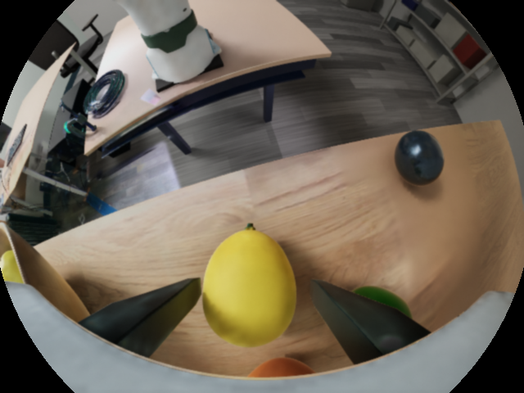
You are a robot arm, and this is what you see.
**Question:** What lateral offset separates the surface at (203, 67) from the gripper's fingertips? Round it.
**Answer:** 0.13 meters left

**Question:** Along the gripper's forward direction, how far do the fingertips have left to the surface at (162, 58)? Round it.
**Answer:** ~0.10 meters

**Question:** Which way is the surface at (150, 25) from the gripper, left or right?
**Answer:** left

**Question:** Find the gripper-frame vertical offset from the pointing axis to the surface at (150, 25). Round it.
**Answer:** 0.38 meters up

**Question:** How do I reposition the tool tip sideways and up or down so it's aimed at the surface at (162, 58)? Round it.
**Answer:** 0.20 meters left, then 0.38 meters up

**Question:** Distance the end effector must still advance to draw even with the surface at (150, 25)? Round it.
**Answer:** ~0.01 meters

